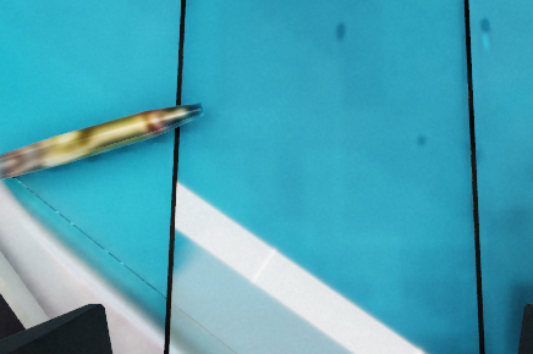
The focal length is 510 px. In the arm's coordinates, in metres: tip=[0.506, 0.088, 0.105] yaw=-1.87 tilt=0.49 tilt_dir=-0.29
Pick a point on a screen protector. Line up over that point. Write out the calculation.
Screen protector: pixel (264, 283)
Going straight down, the gripper lands at: (317, 319)
Gap right in the picture ≈ -0.012 m
Gap up in the picture ≈ 0.008 m
Picture right, in the arm's axes = (cos(yaw), sin(yaw)) = (cos(-1.87), sin(-1.87)) = (-0.295, -0.956)
Picture up, in the arm's axes = (-sin(yaw), cos(yaw)) = (0.956, -0.295)
Move = gap right × picture right + gap up × picture up = -0.012 × (-0.295, -0.956) + 0.008 × (0.956, -0.295) = (0.011, 0.009) m
New position = tip + move = (0.506, 0.088) + (0.011, 0.009) = (0.517, 0.097) m
Length of the move = √(0.011² + 0.009²) = 0.014 m
Lined up before moving (within 0.02 m)? 0.014 < 0.02, so yes
